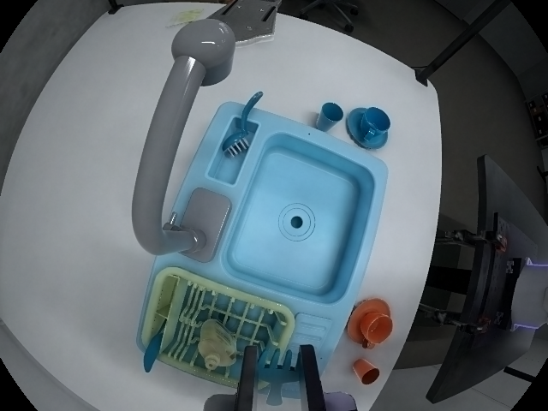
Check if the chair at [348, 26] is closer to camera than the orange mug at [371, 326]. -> nope
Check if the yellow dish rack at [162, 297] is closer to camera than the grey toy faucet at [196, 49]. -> nope
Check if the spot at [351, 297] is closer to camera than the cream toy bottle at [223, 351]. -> nope
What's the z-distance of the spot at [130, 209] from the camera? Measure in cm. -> approximately 33.6 cm
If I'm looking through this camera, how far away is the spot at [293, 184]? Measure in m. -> approximately 0.332 m
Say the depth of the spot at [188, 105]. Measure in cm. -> approximately 9.0 cm
